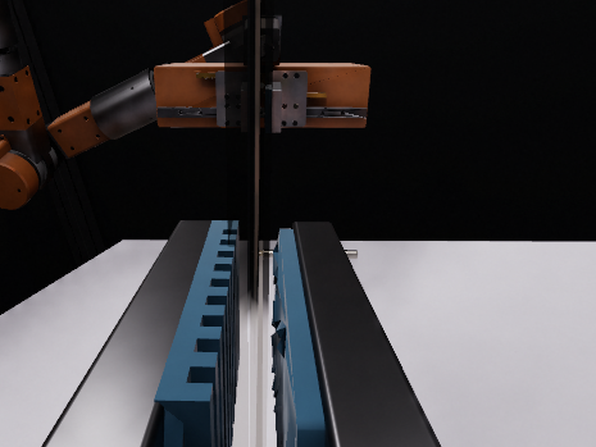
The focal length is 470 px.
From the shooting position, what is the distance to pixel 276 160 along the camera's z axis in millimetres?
1162

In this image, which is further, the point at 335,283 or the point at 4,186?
the point at 4,186

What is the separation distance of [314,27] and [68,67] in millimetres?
734

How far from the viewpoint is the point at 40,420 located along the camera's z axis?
0.238m

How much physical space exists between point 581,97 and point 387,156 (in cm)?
35.3

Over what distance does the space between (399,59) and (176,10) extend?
53.2 cm

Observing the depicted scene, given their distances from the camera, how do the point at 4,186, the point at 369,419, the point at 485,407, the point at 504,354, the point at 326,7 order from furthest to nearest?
the point at 326,7 → the point at 4,186 → the point at 504,354 → the point at 485,407 → the point at 369,419

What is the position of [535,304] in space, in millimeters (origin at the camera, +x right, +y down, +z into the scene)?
(131, 46, 279)

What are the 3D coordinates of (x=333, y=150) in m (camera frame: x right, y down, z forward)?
(0.079, -0.166, 1.101)

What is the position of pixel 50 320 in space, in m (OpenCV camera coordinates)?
(-0.192, 0.076, 0.346)

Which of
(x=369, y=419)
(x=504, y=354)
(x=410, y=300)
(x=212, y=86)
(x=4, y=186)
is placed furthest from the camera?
(x=4, y=186)

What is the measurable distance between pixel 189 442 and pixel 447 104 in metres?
1.020

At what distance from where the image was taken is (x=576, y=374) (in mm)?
223

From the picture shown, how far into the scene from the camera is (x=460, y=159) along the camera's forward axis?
1.007 meters

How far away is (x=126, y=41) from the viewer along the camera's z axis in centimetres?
118.5

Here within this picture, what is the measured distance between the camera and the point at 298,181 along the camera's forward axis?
1159mm

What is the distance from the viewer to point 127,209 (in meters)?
1.415

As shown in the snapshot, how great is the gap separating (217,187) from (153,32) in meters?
0.413

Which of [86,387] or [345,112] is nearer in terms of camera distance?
[86,387]

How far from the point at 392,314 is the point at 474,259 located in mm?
87

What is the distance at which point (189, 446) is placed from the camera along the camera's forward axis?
0.034m

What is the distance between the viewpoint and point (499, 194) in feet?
3.307

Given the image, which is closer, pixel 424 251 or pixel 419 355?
pixel 419 355
